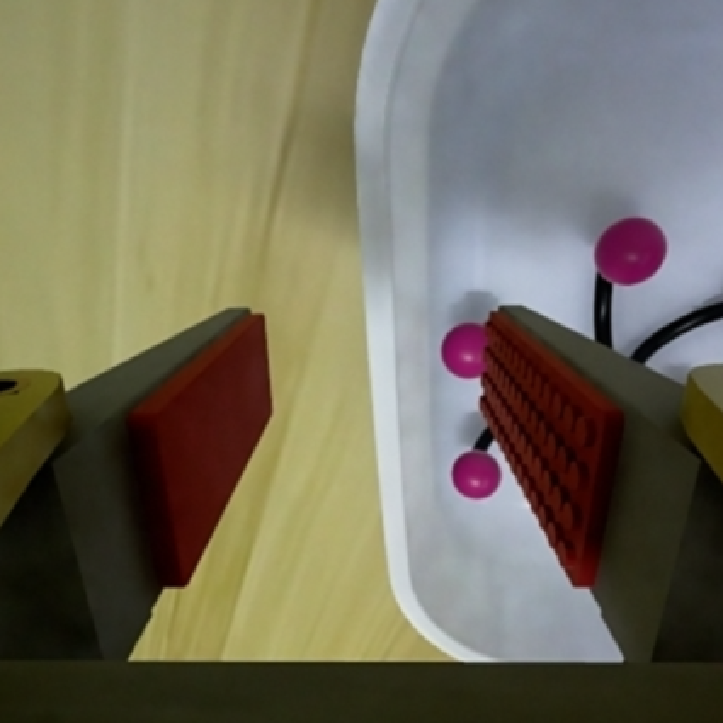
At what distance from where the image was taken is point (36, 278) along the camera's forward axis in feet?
0.808

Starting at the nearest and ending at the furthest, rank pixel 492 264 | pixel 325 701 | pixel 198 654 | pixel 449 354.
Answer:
pixel 325 701 < pixel 449 354 < pixel 492 264 < pixel 198 654

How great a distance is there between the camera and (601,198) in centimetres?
18.8

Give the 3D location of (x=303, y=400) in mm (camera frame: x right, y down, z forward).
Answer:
(-27, 20, 248)

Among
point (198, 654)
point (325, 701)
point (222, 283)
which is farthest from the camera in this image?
point (198, 654)

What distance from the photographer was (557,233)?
0.640ft

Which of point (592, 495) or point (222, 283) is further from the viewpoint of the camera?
point (222, 283)

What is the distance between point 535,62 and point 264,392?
0.143 meters

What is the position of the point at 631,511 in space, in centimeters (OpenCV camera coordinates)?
(2.6, 1.4, 4.8)

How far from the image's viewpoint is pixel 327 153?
0.660 feet

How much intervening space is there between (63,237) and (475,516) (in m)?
0.223

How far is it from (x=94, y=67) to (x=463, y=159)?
0.137 m

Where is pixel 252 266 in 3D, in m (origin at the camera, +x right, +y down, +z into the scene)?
(-0.045, -0.038, 0.225)

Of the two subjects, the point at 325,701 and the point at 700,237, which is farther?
the point at 700,237

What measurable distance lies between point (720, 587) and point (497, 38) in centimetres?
17.3

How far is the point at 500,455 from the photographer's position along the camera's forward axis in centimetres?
23.8

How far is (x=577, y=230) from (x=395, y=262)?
9.0cm

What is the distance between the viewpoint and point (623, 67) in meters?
0.172

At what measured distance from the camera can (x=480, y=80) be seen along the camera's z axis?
177 mm

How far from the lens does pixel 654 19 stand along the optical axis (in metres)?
0.165

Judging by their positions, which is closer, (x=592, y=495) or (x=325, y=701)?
(x=325, y=701)

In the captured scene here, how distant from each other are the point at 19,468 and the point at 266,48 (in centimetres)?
19.2

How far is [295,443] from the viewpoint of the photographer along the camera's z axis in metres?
0.260
